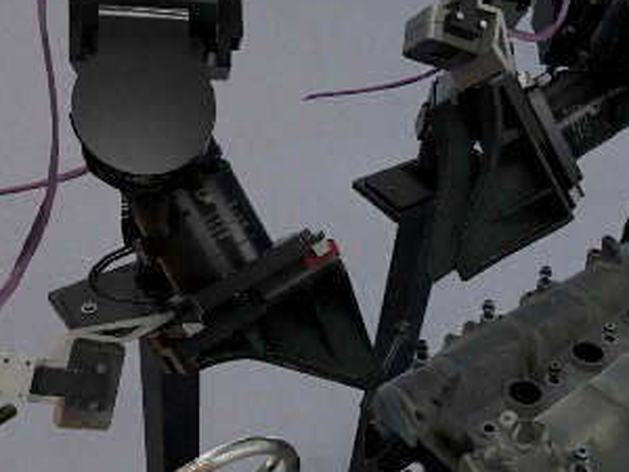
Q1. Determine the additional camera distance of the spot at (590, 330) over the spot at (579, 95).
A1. 18.2 cm.

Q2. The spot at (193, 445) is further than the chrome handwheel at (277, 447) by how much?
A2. 41.8 cm.

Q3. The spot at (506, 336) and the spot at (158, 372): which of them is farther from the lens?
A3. The spot at (158, 372).

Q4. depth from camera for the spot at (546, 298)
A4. 66.6 cm.

